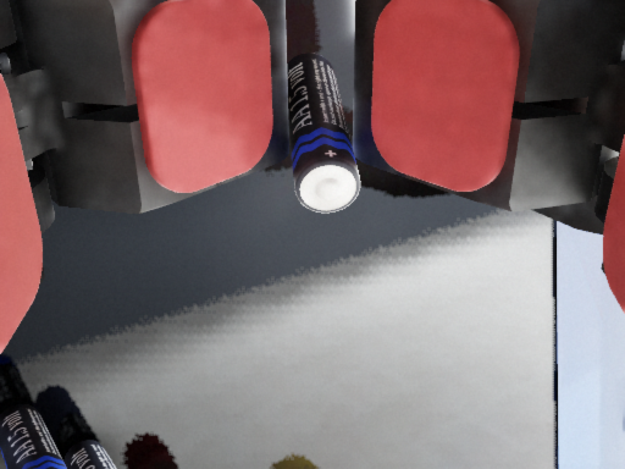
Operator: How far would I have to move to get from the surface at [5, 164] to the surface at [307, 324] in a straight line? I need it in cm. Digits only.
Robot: 18.9
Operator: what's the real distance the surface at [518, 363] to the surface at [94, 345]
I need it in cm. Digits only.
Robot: 22.6
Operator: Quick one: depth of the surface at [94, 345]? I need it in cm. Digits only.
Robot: 21.4
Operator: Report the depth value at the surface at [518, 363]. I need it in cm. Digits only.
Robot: 34.3
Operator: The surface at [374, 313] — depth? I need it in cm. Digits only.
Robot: 28.0
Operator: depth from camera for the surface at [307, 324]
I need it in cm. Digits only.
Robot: 26.1
